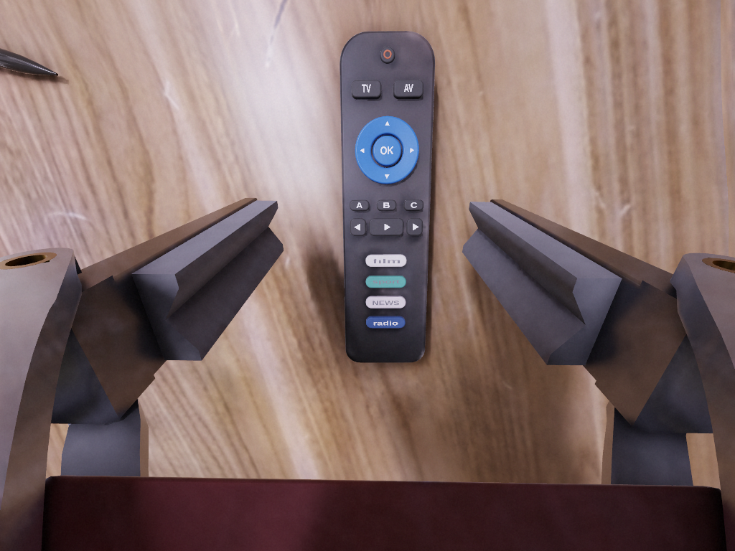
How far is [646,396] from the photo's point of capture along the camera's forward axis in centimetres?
4.5

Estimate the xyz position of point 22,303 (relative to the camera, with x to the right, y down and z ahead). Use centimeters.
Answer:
(-3.6, 0.3, 3.0)

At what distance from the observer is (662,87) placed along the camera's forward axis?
0.14 meters

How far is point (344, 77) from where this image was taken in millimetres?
118

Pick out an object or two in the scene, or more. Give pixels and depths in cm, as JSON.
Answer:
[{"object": "mechanical pencil", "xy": [31, 67], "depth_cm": 12.9}, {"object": "tv remote", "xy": [395, 313], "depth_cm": 13.7}]

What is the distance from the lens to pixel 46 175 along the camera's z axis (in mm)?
144

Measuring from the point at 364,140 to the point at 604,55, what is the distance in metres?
0.12

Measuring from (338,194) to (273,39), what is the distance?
0.238ft

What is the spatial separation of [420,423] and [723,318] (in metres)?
0.16

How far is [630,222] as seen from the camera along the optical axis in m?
0.15

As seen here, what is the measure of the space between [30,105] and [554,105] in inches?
9.62

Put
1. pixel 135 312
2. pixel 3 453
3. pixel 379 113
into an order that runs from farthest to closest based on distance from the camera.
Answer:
pixel 379 113, pixel 135 312, pixel 3 453

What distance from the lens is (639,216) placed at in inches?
5.73

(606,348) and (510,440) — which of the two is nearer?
(606,348)

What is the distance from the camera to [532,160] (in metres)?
0.14

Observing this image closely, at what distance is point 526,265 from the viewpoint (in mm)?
71

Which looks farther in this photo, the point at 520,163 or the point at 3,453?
the point at 520,163

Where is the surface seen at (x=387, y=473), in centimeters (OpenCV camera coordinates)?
(1.2, 11.7, 17.5)
